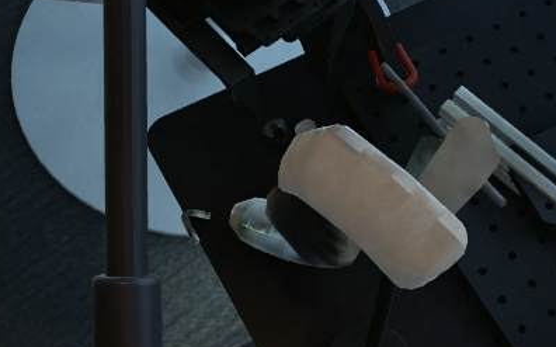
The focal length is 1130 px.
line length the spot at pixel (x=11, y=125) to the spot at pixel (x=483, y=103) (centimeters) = 116
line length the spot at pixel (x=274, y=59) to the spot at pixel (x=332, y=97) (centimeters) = 102
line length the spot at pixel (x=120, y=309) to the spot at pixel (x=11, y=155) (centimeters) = 145
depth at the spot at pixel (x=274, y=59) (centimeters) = 189
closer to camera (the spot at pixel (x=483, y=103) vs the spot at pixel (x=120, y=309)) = spot at pixel (x=120, y=309)
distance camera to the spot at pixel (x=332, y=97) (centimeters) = 88
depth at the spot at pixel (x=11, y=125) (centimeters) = 184
